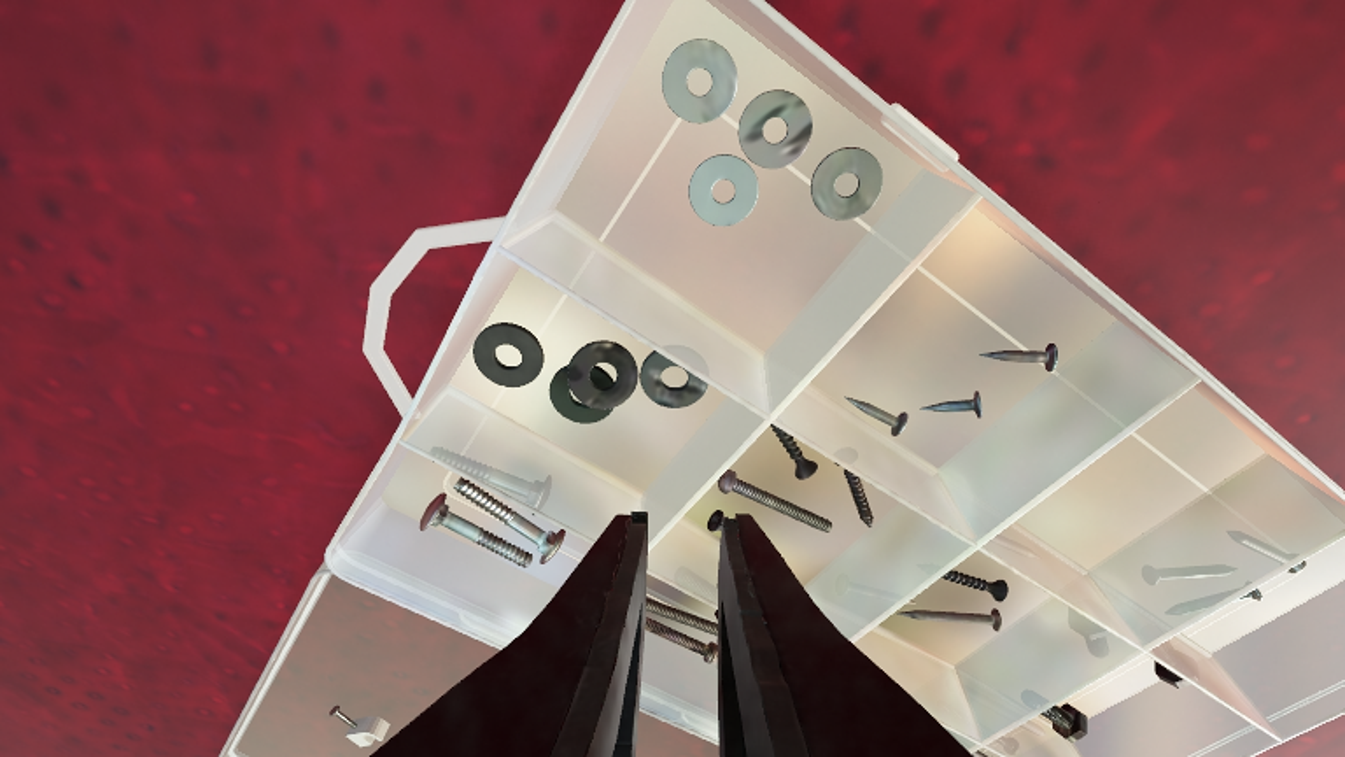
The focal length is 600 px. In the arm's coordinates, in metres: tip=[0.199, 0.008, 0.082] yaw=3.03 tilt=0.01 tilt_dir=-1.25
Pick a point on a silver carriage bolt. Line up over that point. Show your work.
Silver carriage bolt: pixel (438, 512)
Going straight down, the gripper lands at: (688, 394)
Error right in the image: about -0.064 m
Error up in the image: about -0.033 m
Image right, in the arm's axes = (cos(yaw), sin(yaw)) = (cos(3.03), sin(3.03)) = (-0.994, 0.111)
Image up, in the arm's axes = (-sin(yaw), cos(yaw)) = (-0.111, -0.994)
Move = error right * image right + error up * image up = -0.064 * (-0.994, 0.111) + (-0.033) * (-0.111, -0.994) = (0.067, 0.026) m
Goal = tip + move = (0.199, 0.008) + (0.067, 0.026) = (0.266, 0.034) m
Distance to move = sqrt(0.067^2 + 0.026^2) = 0.072 m
Lined up before moving (within 0.02 m)? 0.072 >= 0.02, so no
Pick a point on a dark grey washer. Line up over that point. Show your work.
Dark grey washer: pixel (577, 382)
Going straight down, the gripper lands at: (688, 394)
Error right in the image: about -0.026 m
Error up in the image: about 0.004 m
Image right, in the arm's axes = (cos(yaw), sin(yaw)) = (cos(3.03), sin(3.03)) = (-0.994, 0.111)
Image up, in the arm's axes = (-sin(yaw), cos(yaw)) = (-0.111, -0.994)
Move = error right * image right + error up * image up = -0.026 * (-0.994, 0.111) + 0.004 * (-0.111, -0.994) = (0.025, -0.007) m
Goal = tip + move = (0.199, 0.008) + (0.025, -0.007) = (0.224, 0.001) m
Distance to move = sqrt(0.025^2 + (-0.007)^2) = 0.026 m
Lined up before moving (within 0.02 m)? 0.026 >= 0.02, so no
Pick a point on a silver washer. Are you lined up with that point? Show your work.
Silver washer: pixel (787, 107)
Going straight down, the gripper lands at: (688, 394)
Error right in the image: about 0.017 m
Error up in the image: about 0.063 m
Image right, in the arm's axes = (cos(yaw), sin(yaw)) = (cos(3.03), sin(3.03)) = (-0.994, 0.111)
Image up, in the arm's axes = (-sin(yaw), cos(yaw)) = (-0.111, -0.994)
Move = error right * image right + error up * image up = 0.017 * (-0.994, 0.111) + 0.063 * (-0.111, -0.994) = (-0.024, -0.061) m
Goal = tip + move = (0.199, 0.008) + (-0.024, -0.061) = (0.175, -0.053) m
Distance to move = sqrt((-0.024)^2 + (-0.061)^2) = 0.066 m
Lined up (within 0.02 m)? 0.066 >= 0.02, so no
